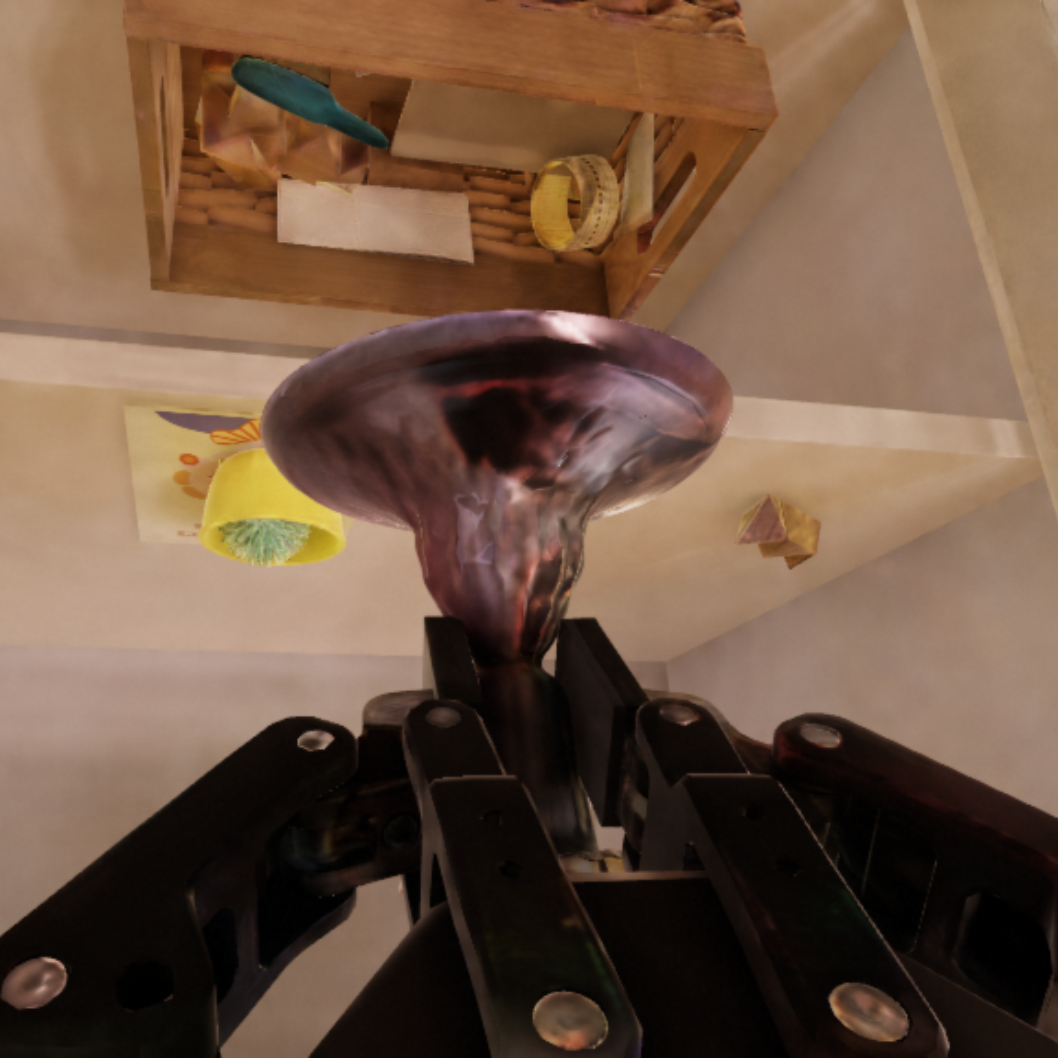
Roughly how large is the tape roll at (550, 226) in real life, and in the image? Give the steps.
Physical span ≈ 5.2 cm
Edge pixels: (574, 156), (574, 249)
Span in the image = 249 - 156 = 93 px
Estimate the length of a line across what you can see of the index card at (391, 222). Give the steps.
Physical span ≈ 12.1 cm
Edge pixels: (277, 212), (470, 229)
Span in the image = √((470 - 277)² + (229 - 212)²) = 194 px
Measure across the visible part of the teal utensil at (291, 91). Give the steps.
Physical span ≈ 9.6 cm
Edge pixels: (233, 62), (387, 139)
Span in the image = √((387 - 233)² + (139 - 62)²) = 172 px
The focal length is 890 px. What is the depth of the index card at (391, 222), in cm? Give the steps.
Distance from the camera = focal length · physical span / span in the image = 890 · 12.1 / 194 = 55.5 cm
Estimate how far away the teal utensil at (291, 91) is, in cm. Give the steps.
Distance from the camera = focal length · physical span / span in the image = 890 · 9.6 / 172 = 49.7 cm
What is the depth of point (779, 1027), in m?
0.077
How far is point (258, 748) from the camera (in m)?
0.118
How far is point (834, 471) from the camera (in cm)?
40.1
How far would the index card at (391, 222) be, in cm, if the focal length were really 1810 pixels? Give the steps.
Distance from the camera = focal length · physical span / span in the image = 1810 · 12.1 / 194 = 112.9 cm
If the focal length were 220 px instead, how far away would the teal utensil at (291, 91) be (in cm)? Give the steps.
Distance from the camera = focal length · physical span / span in the image = 220 · 9.6 / 172 = 12.3 cm
